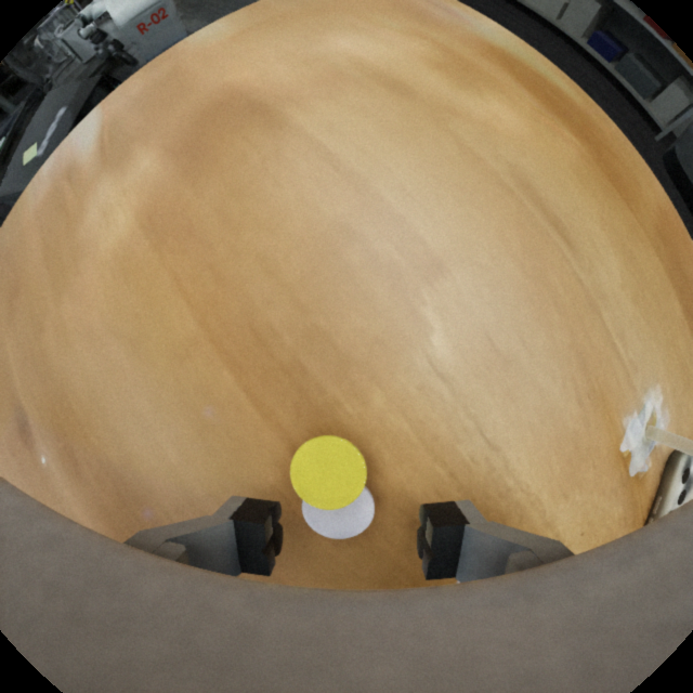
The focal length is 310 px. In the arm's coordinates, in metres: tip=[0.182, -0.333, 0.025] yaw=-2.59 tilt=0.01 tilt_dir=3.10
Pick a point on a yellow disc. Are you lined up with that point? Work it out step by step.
Yellow disc: at (324, 460)
Going straight down, the gripper lands at: (351, 491)
Gap right in the picture: about -0.011 m
Gap up in the picture: about 0.011 m
Picture right, in the arm's axes = (cos(yaw), sin(yaw)) = (cos(-2.59), sin(-2.59)) = (-0.852, -0.524)
Picture up, in the arm's axes = (-sin(yaw), cos(yaw)) = (0.524, -0.852)
Move = gap right * picture right + gap up * picture up = -0.011 * (-0.852, -0.524) + 0.011 * (0.524, -0.852) = (0.015, -0.004) m
New position = tip + move = (0.182, -0.333) + (0.015, -0.004) = (0.197, -0.337) m
Distance to move = sqrt(0.015^2 + (-0.004)^2) = 0.016 m
Lined up (within 0.02 m)? 0.016 < 0.02, so yes
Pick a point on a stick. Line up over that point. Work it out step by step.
Stick: at (666, 435)
Going straight down, the gripper lands at: (351, 491)
Gap right in the picture: about 0.167 m
Gap up in the picture: about 0.009 m
Picture right, in the arm's axes = (cos(yaw), sin(yaw)) = (cos(-2.59), sin(-2.59)) = (-0.852, -0.524)
Picture up, in the arm's axes = (-sin(yaw), cos(yaw)) = (0.524, -0.852)
Move = gap right * picture right + gap up * picture up = 0.167 * (-0.852, -0.524) + 0.009 * (0.524, -0.852) = (-0.138, -0.095) m
New position = tip + move = (0.182, -0.333) + (-0.138, -0.095) = (0.044, -0.428) m
Distance to move = sqrt((-0.138)^2 + (-0.095)^2) = 0.168 m
Already lined up (within 0.02 m)? 0.168 >= 0.02, so no
